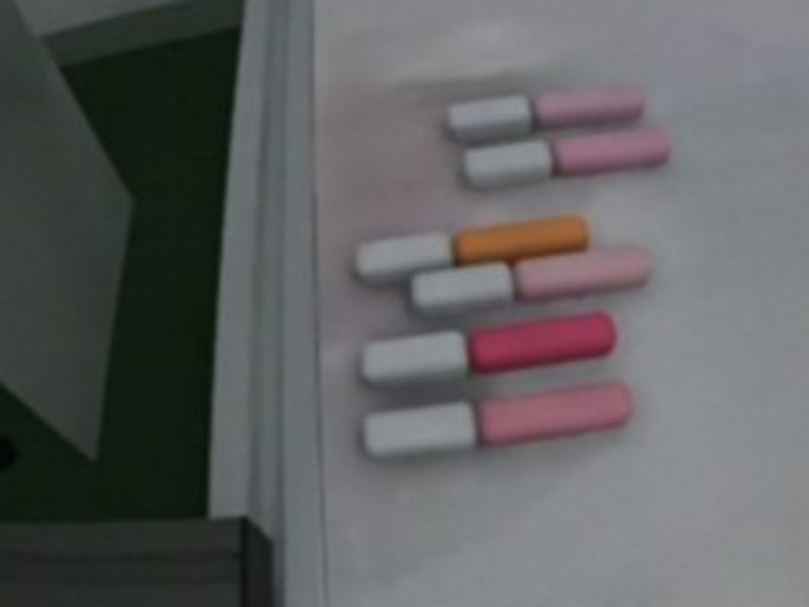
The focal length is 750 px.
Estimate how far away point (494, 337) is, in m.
0.237
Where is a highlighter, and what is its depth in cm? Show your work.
Location: (559, 271)
Endpoints: (412, 298), (652, 264)
Apparent size = sqrt((652 - 412)^2 + (298 - 264)^2) = 242 px
Actual size ≈ 8.4 cm
Depth = focal length * actual size / apparent size = 750 * 8.4 / 242 = 26.0 cm
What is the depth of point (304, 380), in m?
0.260
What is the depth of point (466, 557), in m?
0.210
